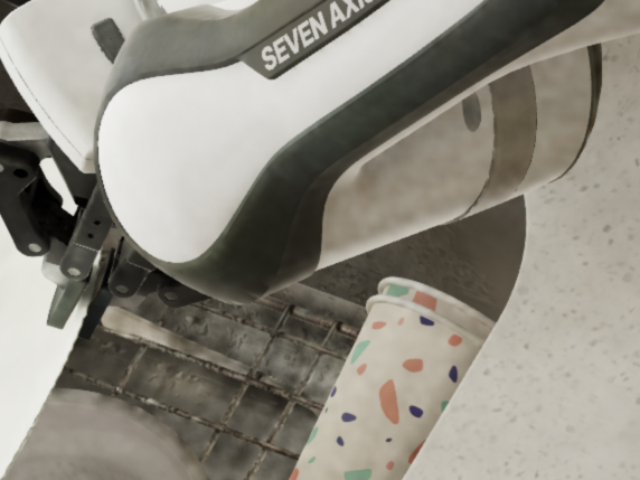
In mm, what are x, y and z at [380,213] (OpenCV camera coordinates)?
(20, -9, 1418)

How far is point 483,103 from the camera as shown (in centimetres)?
143.0

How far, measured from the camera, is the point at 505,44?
4.241 ft

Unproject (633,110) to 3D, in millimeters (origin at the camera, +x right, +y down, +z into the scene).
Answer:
(129, -53, 1768)

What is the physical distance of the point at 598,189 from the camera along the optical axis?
175.0 cm

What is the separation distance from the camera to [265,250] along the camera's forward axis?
4.569ft

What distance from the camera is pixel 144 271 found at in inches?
65.74

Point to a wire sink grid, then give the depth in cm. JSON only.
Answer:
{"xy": [265, 302], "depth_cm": 203.4}

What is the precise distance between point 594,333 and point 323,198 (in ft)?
1.143

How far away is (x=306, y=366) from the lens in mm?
2031

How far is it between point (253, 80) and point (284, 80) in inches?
0.57

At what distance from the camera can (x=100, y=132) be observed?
1.424 m

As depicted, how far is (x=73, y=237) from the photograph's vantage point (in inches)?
65.30

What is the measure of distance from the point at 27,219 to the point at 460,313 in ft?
0.985

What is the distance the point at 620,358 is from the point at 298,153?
0.370 meters
